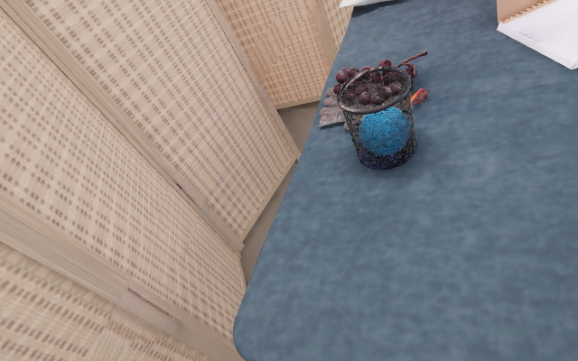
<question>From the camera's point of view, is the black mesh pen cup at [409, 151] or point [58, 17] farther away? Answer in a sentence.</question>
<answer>Looking at point [58, 17] and the black mesh pen cup at [409, 151], the one further back is point [58, 17].</answer>
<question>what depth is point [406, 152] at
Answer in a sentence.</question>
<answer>The photo places point [406, 152] at a depth of 425 millimeters.</answer>
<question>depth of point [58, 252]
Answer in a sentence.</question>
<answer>From the look of it, point [58, 252] is 514 millimeters from the camera.</answer>
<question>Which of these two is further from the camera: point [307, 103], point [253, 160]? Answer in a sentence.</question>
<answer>Between point [253, 160] and point [307, 103], the one that lies farther from the camera is point [307, 103].</answer>
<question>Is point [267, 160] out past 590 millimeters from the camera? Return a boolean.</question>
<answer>true</answer>
